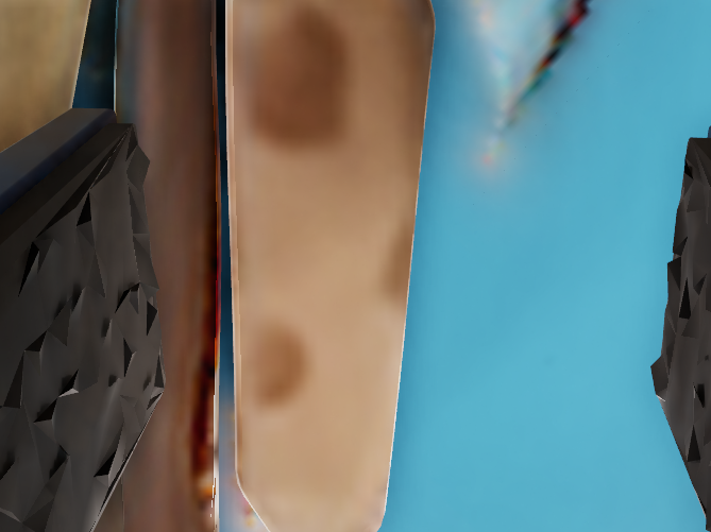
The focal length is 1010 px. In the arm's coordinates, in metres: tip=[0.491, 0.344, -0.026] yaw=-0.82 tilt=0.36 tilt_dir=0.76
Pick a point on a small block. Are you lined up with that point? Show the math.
Small block: pixel (314, 229)
Where the gripper would land: (420, 257)
Offset right in the picture ≈ -0.010 m
Offset up in the picture ≈ 0.002 m
Picture right, in the arm's axes = (cos(yaw), sin(yaw)) = (cos(-0.82), sin(-0.82)) = (0.682, -0.731)
Picture up, in the arm's axes = (-sin(yaw), cos(yaw)) = (0.731, 0.682)
Move = offset right * picture right + offset up * picture up = -0.010 * (0.682, -0.731) + 0.002 * (0.731, 0.682) = (-0.005, 0.009) m
Goal = tip + move = (0.491, 0.344) + (-0.005, 0.009) = (0.486, 0.353) m
Length of the move = sqrt((-0.005)^2 + 0.009^2) = 0.010 m
Lined up (within 0.02 m)? 0.010 < 0.02, so yes
